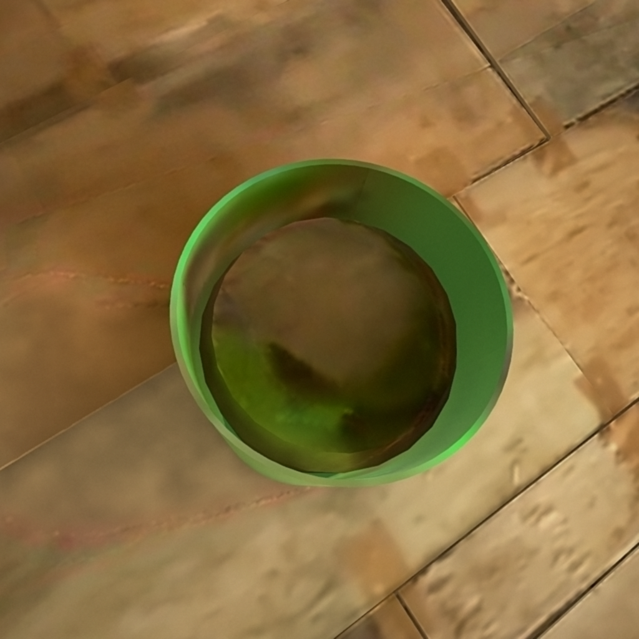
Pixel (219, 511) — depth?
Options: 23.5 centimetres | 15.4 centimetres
23.5 centimetres

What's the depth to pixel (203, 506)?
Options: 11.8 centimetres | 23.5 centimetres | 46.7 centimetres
23.5 centimetres

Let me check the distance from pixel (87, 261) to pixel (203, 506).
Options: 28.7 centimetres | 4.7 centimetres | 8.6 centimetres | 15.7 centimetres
8.6 centimetres

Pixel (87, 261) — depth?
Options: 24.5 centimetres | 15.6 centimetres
24.5 centimetres

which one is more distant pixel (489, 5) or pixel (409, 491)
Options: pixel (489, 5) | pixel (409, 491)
pixel (489, 5)

